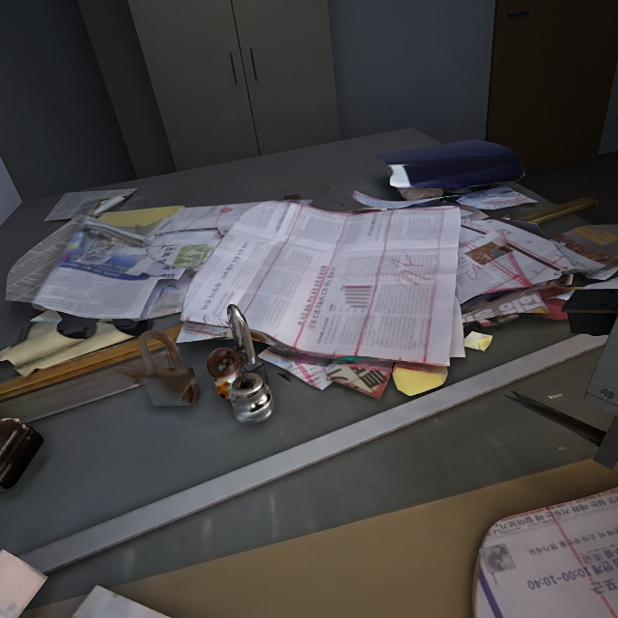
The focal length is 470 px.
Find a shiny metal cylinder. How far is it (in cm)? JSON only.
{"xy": [250, 397], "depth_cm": 47.1}
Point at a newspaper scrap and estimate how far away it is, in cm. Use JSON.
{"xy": [58, 266], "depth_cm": 77.0}
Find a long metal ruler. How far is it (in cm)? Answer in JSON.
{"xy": [399, 415], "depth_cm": 46.6}
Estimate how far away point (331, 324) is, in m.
0.584
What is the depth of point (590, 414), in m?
0.442
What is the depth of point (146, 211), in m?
1.058
